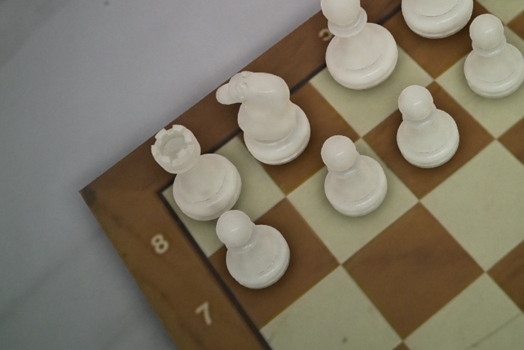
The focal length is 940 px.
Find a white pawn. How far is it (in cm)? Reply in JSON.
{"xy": [264, 248], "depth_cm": 23.0}
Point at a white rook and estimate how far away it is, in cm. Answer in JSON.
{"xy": [212, 183], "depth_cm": 24.4}
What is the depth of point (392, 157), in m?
0.246
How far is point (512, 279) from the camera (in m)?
0.221
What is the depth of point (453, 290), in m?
0.223
